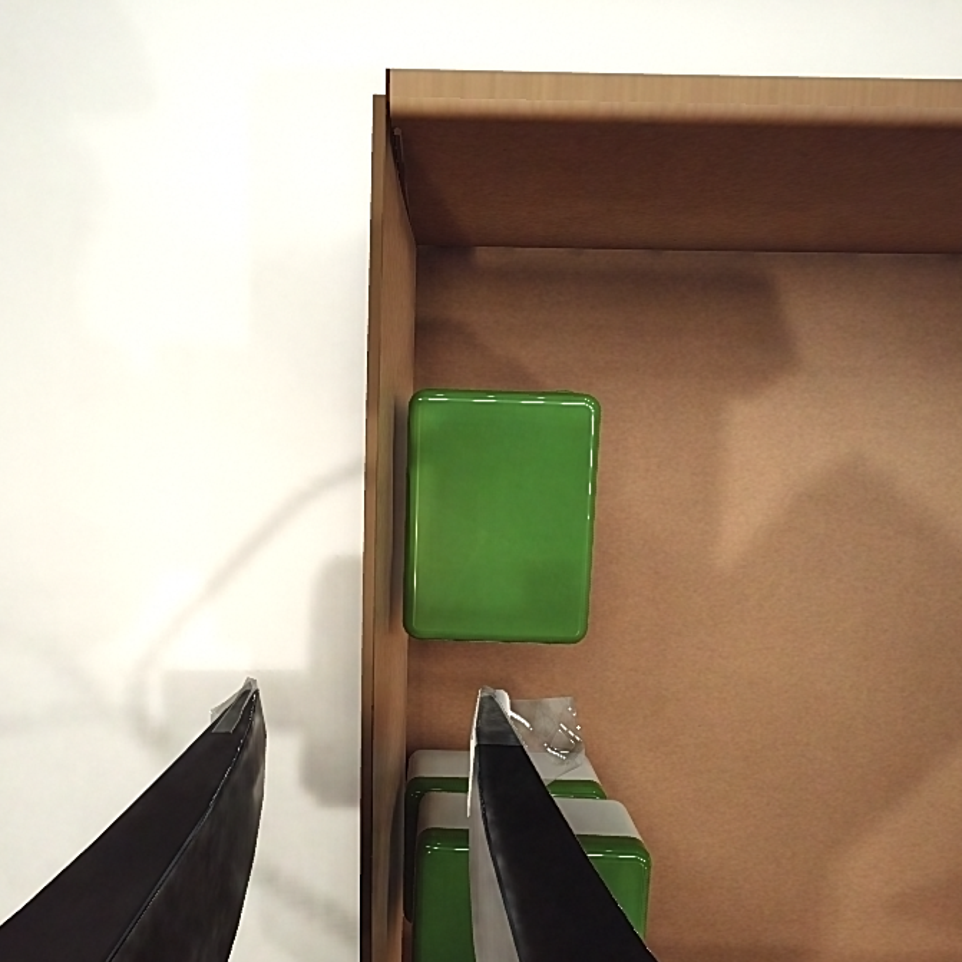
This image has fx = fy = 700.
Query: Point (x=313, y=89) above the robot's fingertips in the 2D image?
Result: yes
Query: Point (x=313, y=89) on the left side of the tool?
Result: yes
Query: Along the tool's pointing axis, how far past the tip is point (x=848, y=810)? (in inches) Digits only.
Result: 1.5
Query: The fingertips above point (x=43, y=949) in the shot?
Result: yes
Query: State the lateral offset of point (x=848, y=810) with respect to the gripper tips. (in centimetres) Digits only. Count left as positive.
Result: -11.1
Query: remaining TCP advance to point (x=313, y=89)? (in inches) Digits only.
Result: 4.2
